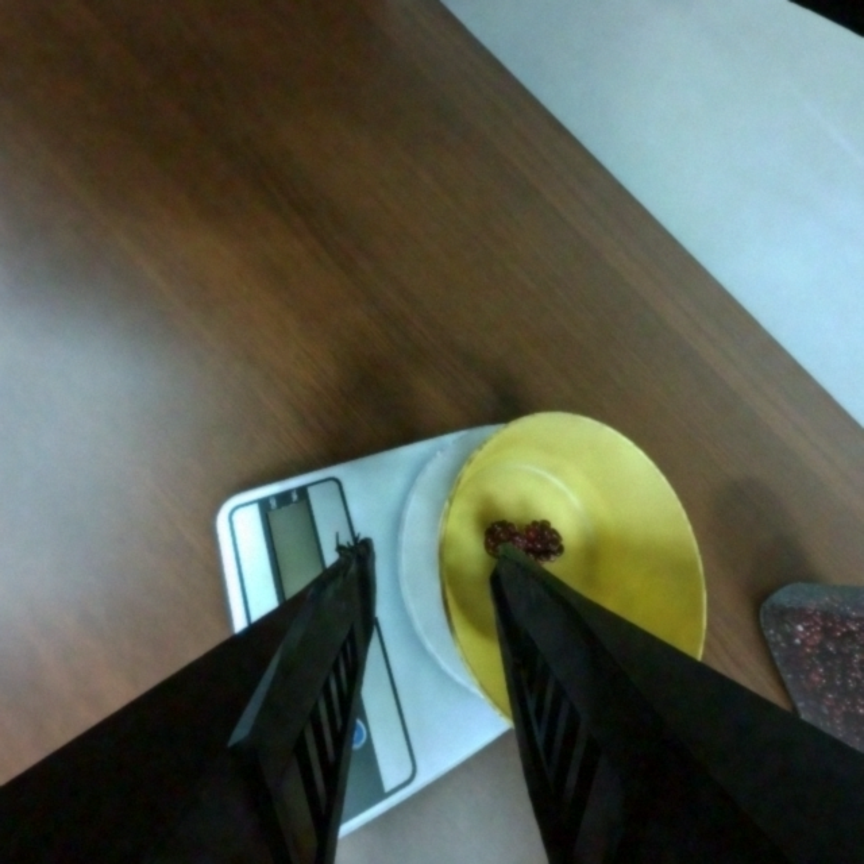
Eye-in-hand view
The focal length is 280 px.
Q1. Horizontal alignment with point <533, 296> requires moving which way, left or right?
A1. Looks like right.

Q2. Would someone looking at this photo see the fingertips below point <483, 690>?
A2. No.

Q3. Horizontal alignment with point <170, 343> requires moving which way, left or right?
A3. Looks like left.

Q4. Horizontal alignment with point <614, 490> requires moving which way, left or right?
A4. Looks like right.

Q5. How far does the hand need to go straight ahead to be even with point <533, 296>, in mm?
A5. Approx. 217 mm.

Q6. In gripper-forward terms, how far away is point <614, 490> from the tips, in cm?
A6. About 5.5 cm, forward only.

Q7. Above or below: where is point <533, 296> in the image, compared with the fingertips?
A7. In the image, point <533, 296> is above the fingertips.

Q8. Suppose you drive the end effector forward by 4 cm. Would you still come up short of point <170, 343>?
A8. Yes.

